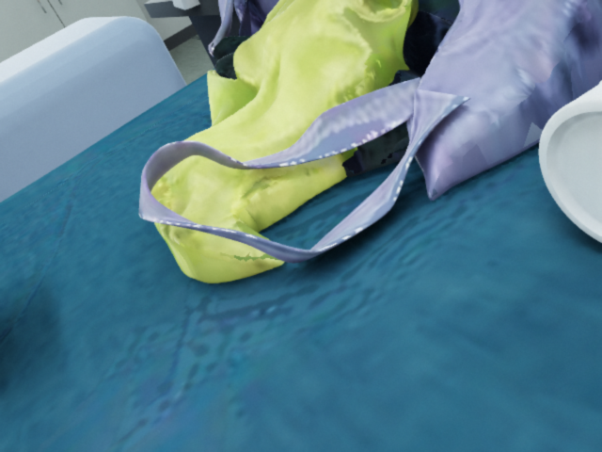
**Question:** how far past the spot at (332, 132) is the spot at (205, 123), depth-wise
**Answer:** 10.6 centimeters.

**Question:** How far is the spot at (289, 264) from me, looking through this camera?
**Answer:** 15.2 centimeters.

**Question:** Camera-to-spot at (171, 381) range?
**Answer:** 13.4 centimeters.

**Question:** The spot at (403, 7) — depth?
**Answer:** 18.7 centimeters.

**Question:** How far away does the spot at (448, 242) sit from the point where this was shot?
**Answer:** 13.4 centimeters.

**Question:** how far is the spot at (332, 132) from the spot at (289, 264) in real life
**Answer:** 4.2 centimeters.

